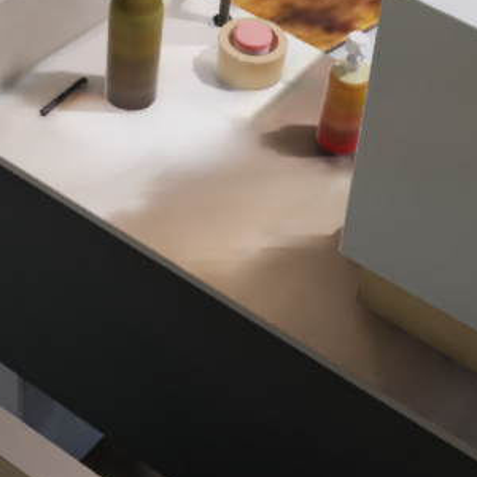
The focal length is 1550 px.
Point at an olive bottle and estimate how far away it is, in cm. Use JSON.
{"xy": [127, 2], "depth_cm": 218.5}
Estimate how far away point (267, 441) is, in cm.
226.5
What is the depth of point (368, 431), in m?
2.089
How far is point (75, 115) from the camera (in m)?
2.309
